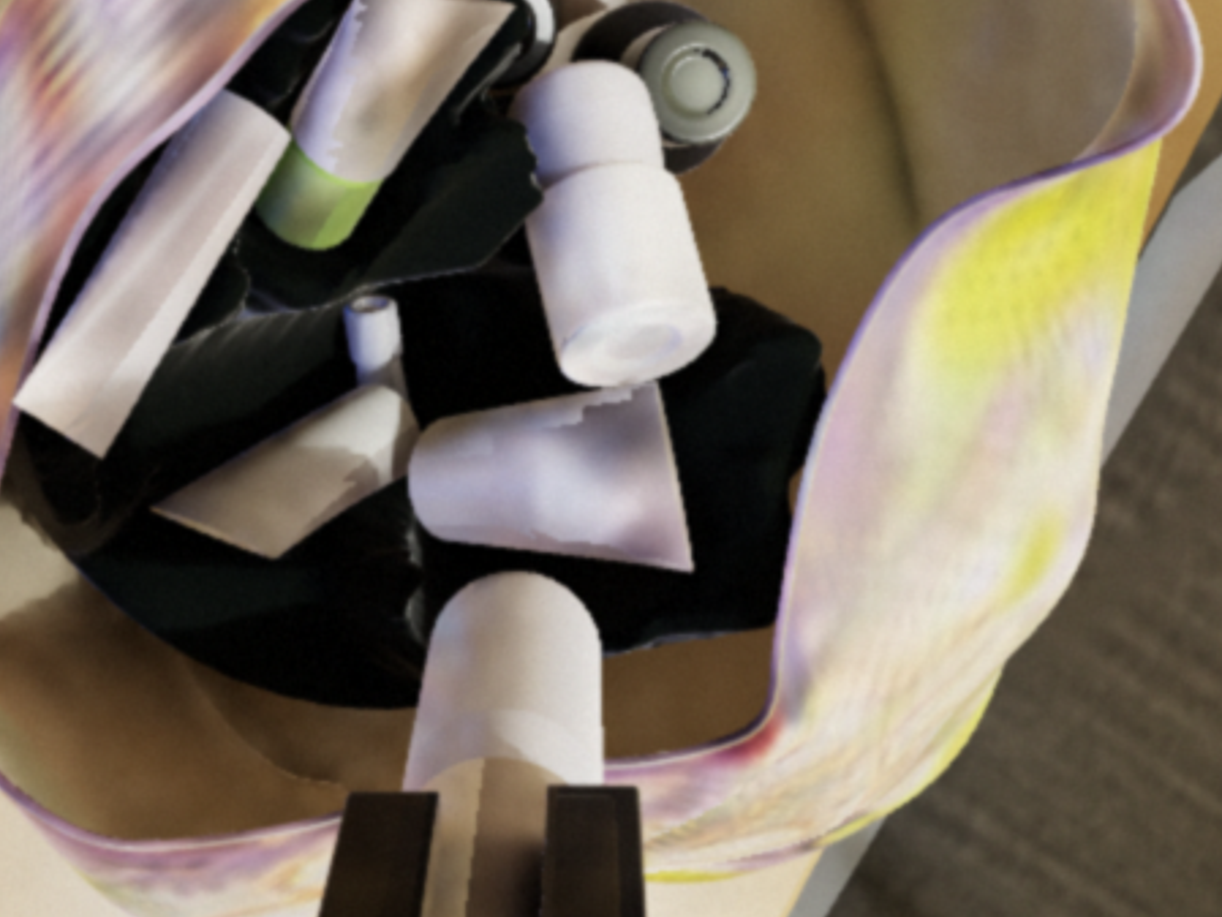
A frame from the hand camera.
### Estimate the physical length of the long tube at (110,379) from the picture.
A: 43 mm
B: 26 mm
A

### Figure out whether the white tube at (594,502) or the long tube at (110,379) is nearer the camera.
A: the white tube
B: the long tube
B

